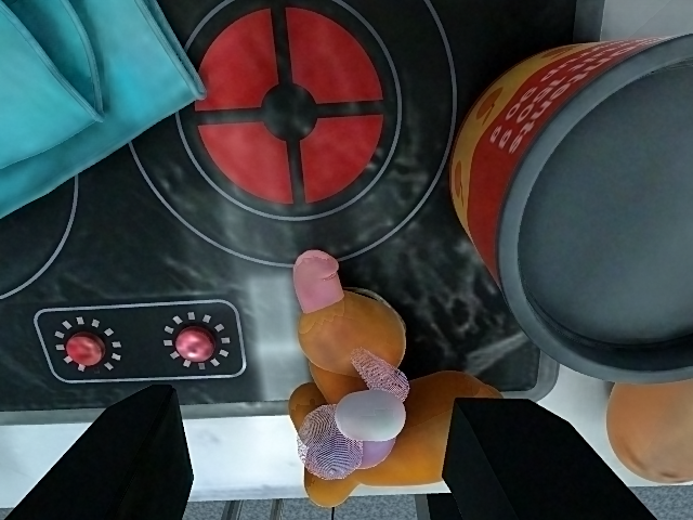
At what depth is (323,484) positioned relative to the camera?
0.142m

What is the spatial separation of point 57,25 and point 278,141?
59 mm

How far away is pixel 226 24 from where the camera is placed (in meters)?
0.123

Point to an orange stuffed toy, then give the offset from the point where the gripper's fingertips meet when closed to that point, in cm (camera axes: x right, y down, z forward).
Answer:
[356,352], offset (0.7, -0.8, 4.0)

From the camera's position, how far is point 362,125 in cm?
13.2

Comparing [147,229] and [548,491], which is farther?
[147,229]

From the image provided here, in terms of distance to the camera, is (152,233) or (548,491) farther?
(152,233)

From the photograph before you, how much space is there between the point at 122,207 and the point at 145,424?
86 mm

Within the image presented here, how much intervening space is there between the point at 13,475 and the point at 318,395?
0.141 meters

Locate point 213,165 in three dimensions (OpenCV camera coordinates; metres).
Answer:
(-0.038, -0.027, 0.138)

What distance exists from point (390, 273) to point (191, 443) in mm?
103

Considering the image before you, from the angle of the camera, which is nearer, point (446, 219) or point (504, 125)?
point (504, 125)

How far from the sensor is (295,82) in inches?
5.06

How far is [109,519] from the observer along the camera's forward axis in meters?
0.061

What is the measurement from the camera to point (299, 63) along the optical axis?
0.127 metres

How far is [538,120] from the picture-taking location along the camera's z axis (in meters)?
0.084

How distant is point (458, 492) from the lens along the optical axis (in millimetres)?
86

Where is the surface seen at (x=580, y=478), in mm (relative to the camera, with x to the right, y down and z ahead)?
(33, 31, 68)
